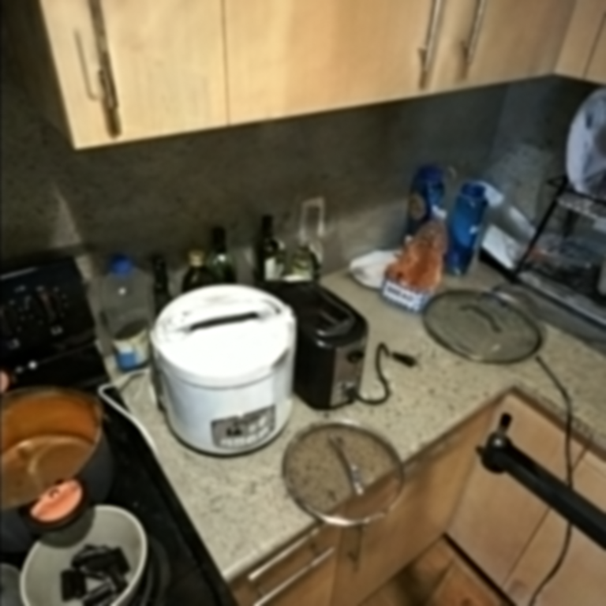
Is the spot at pixel (151, 200) nearer to the camera than the white appliance at (204, 376), or the other way round?
(A) the spot at pixel (151, 200)
(B) the white appliance at (204, 376)

B

I need to know which of the spot at pixel (519, 80) and the glass pot lid at (337, 473) is farther from the camera.
(A) the spot at pixel (519, 80)
(B) the glass pot lid at (337, 473)

A

What distance is the spot at pixel (446, 450) from the camera at?
(A) 122 centimetres
(B) 58 centimetres

A

